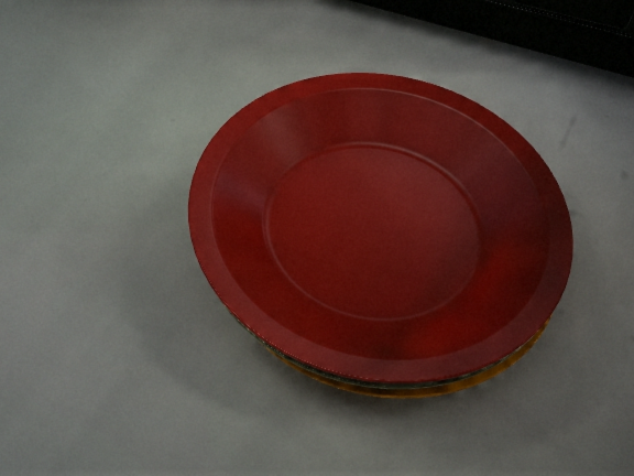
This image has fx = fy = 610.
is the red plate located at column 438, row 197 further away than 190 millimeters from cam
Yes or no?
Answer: Yes
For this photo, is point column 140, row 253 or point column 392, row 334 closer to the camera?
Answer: Point column 392, row 334
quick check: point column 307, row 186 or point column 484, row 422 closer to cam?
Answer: Point column 484, row 422
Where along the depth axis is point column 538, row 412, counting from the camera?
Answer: 271 millimeters
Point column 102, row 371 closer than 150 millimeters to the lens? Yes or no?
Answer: No
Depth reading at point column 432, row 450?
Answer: 259 millimeters
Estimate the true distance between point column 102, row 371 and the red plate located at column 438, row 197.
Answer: 183 millimeters
